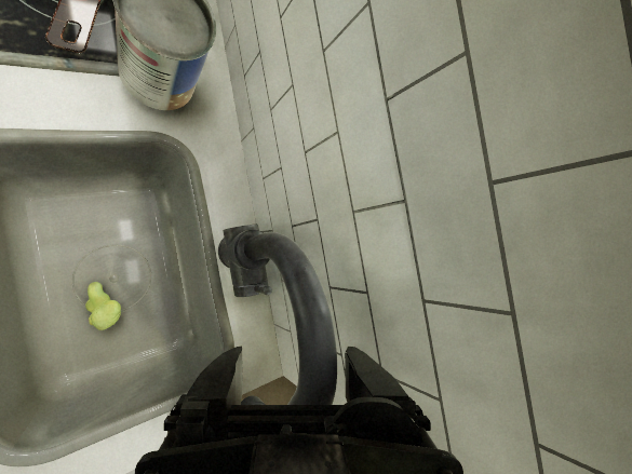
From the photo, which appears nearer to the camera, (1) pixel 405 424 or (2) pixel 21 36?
(1) pixel 405 424

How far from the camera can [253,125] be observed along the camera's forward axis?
0.26 m

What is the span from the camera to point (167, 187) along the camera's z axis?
0.29 metres

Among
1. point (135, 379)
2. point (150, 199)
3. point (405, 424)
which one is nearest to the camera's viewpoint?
point (405, 424)

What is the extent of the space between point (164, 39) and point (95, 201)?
171 millimetres

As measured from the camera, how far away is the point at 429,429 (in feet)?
0.36

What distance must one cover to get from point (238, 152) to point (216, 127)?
3.2cm

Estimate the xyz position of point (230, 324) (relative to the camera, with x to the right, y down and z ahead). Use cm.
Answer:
(-8.7, 8.5, 26.9)

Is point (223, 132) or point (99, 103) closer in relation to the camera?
point (99, 103)

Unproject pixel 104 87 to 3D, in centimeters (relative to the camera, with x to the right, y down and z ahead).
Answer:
(-18.3, -12.8, 21.8)

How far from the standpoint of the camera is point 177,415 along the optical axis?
4.11 inches

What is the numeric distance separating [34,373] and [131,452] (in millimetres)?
107

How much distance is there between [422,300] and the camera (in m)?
0.14

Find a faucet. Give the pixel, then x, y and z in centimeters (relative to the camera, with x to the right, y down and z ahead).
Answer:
(317, 307), at (-0.2, 3.6, 14.6)

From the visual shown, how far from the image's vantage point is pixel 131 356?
0.872 feet

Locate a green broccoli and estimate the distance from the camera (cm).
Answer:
[104,320], 23.6 cm

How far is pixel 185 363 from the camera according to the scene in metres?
0.28

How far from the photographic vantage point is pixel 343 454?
0.279 ft

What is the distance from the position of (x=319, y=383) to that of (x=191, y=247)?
0.634 ft
